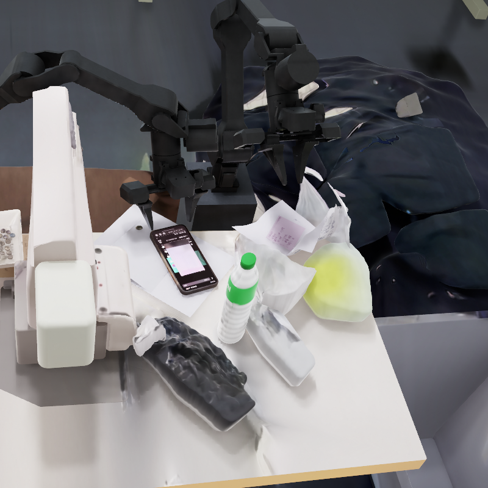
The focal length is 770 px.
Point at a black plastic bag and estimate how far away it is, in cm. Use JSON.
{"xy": [199, 373], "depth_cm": 129.0}
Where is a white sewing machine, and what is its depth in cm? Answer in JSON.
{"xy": [71, 350], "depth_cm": 110.6}
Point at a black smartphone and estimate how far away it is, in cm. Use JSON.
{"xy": [179, 262], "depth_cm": 153.6}
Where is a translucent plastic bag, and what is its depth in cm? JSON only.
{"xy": [326, 294], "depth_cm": 146.5}
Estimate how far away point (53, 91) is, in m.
1.328
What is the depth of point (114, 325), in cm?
128.6
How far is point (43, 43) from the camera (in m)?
3.216
